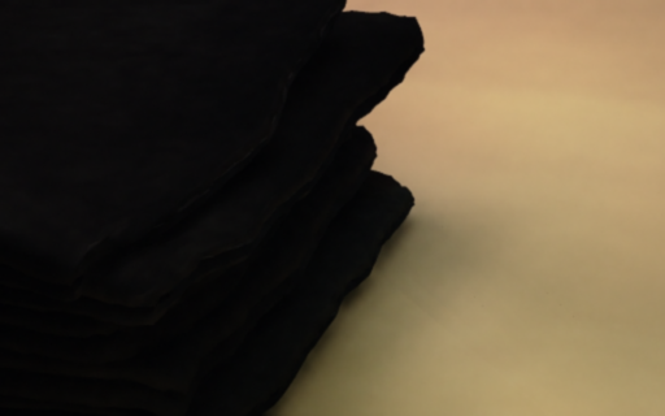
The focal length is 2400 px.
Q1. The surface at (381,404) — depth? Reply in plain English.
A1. I'd estimate 19.5 inches.

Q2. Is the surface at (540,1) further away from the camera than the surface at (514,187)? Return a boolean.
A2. True

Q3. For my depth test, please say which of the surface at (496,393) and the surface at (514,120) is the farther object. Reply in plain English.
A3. The surface at (514,120) lies farther out.

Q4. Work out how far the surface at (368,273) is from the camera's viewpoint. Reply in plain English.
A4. Around 21.8 inches.

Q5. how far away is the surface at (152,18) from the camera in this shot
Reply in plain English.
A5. It's 22.5 inches away.

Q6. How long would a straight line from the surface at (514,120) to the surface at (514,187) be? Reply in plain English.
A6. Approximately 2.2 inches.

